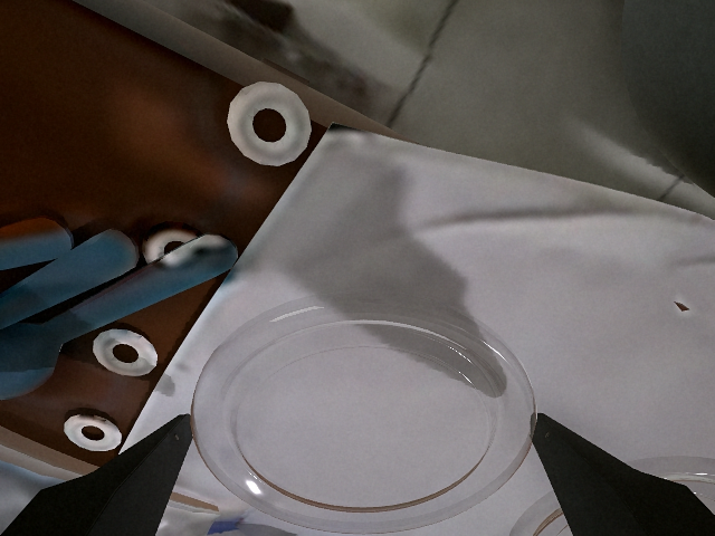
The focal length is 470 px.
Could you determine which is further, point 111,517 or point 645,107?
point 645,107

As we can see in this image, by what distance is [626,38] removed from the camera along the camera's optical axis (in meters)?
0.40

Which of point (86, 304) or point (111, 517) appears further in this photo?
point (86, 304)

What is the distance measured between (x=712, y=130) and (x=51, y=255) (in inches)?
15.71

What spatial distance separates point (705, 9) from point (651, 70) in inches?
2.99

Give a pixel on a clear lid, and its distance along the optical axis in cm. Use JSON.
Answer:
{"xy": [330, 404], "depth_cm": 10.6}

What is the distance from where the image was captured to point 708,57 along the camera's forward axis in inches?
11.94

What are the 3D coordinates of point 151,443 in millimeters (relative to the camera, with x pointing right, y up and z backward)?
(-40, -34, -91)

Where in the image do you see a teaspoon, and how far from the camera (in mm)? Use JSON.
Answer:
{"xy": [69, 276], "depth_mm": 94}

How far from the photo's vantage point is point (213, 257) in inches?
3.70

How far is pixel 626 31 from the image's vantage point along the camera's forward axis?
400mm

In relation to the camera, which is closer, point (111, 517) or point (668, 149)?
point (111, 517)

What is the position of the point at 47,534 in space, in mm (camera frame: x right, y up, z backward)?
(-43, -37, -65)

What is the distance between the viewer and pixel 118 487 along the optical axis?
0.07 meters

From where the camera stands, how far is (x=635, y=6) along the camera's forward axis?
380 mm

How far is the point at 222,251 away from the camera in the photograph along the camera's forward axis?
0.09m

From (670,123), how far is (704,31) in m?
0.09

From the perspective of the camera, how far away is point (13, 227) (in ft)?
0.30
